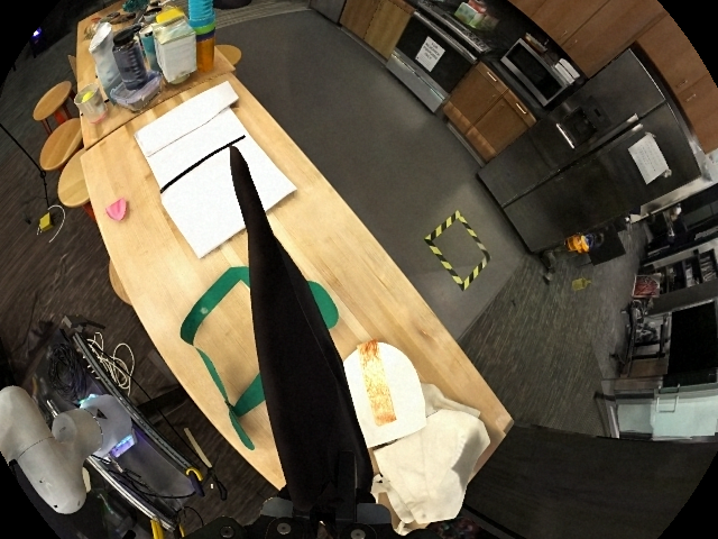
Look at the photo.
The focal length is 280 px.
### how far away is the cream cloth seen at column 432, row 473 from the camera in this shot
Answer in m. Number only.
0.545

### What's the depth of the white container seen at column 171, row 60 in this frame (m)? Number only.
0.523

### Check which of pixel column 190, row 416 and pixel column 295, row 394 is farther from the camera.
pixel column 190, row 416

